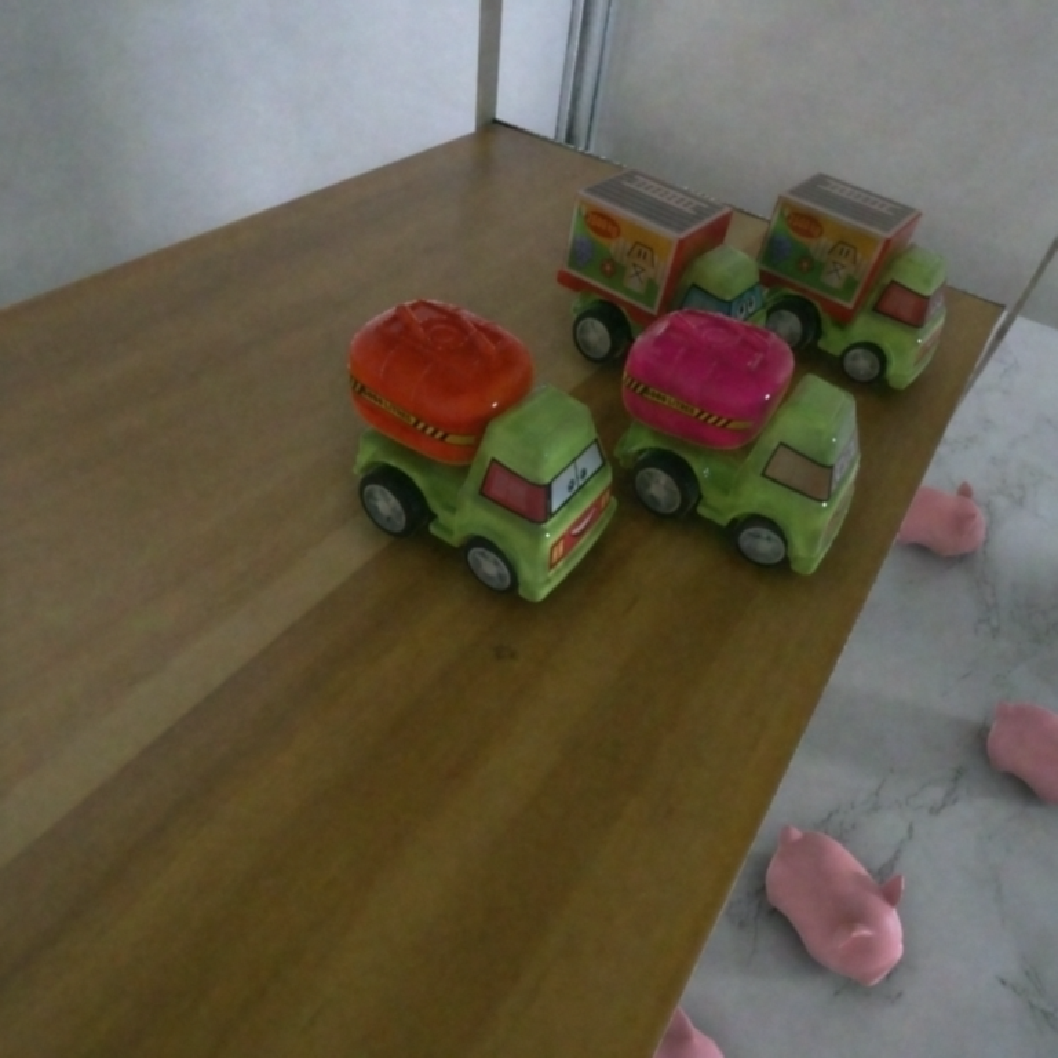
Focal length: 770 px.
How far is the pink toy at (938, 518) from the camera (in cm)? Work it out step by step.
Physical size ≈ 3.4 cm
Opposite edges: (935, 489), (943, 554)
Size in pixels = √((943 - 935)² + (554 - 489)²) = 65 px
Distance from the camera = focal length · physical size / size in pixels = 770 · 3.4 / 65 = 40.3 cm
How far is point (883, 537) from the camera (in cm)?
15.9
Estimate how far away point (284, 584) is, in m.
0.133
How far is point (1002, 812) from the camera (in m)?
0.300
